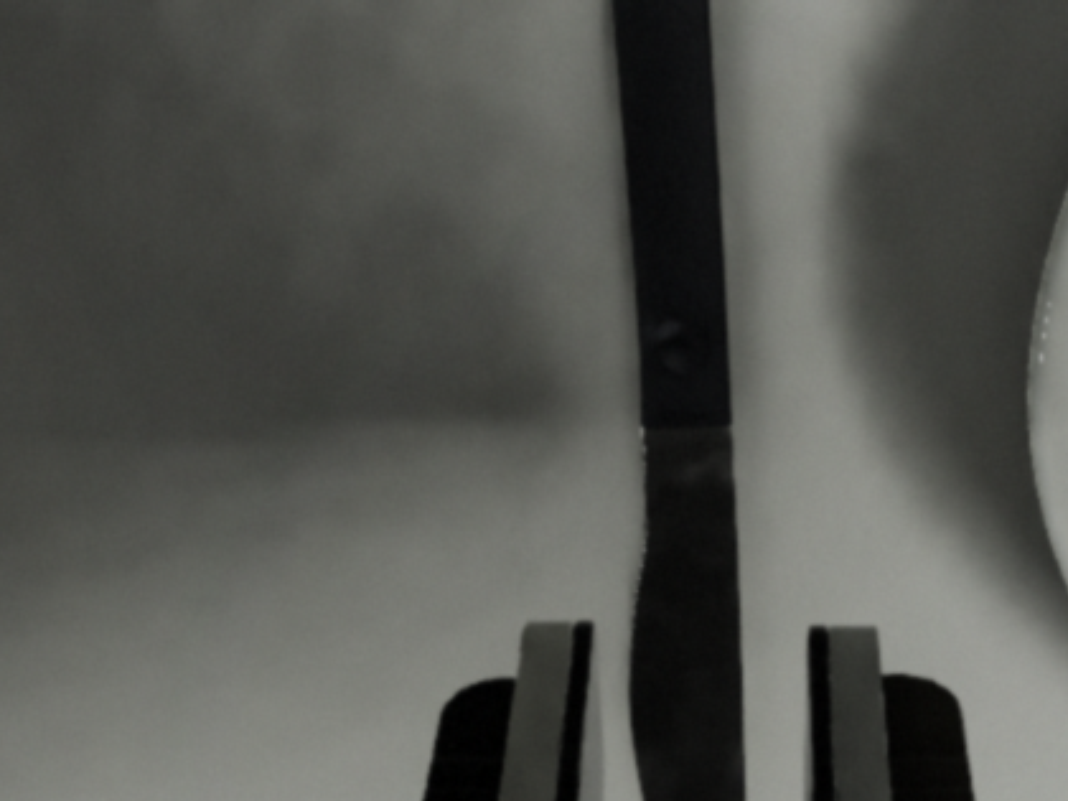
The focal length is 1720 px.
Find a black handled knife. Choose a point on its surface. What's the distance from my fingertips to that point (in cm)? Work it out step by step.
Where the fingertips would meet: pixel (702, 698), depth ~ 16.7 cm
Black handled knife: pixel (664, 118), depth ~ 19.6 cm
Forward = object depth - fingertip depth = 19.6 - 16.7 = 2.9 cm
Right of the fingertips ~ -0.5 cm
Down from the fingertips ~ -6.4 cm
Distance = sqrt(forward**2 + right**2 + down**2) = sqrt(2.9**2 + (-0.5)**2 + (-6.4)**2) = 7.0 cm
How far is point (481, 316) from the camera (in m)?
0.216
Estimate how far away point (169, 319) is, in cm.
21.6
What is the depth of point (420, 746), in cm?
25.9
